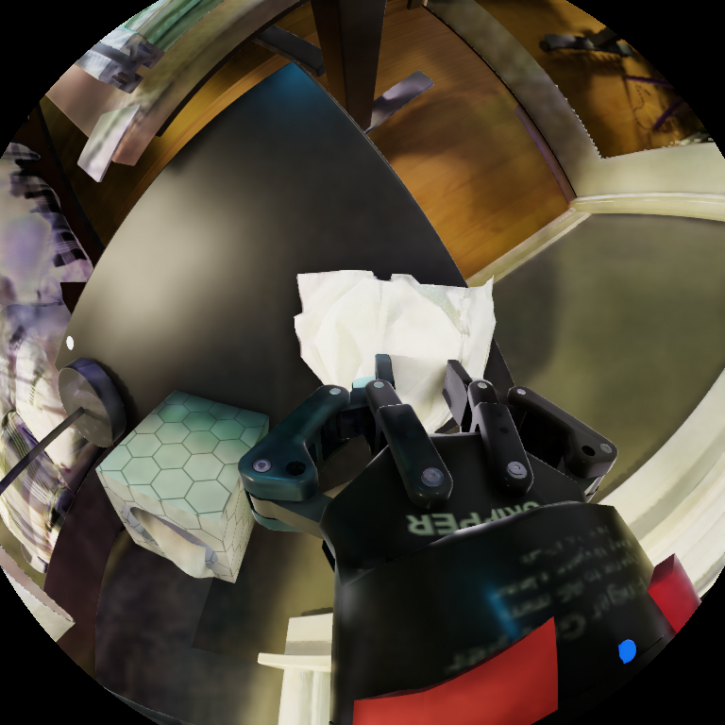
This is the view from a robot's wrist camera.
point-to-point distance the table lamp @ <87, 403>–the tissue box @ <186, 456>: 20.3 centimetres
viewer distance to the tissue box @ <186, 456>: 18.1 centimetres
farther of the table lamp @ <87, 403> and the spot at <192, 106>: the spot at <192, 106>
measured depth of the spot at <633, 283>: 34.2 centimetres
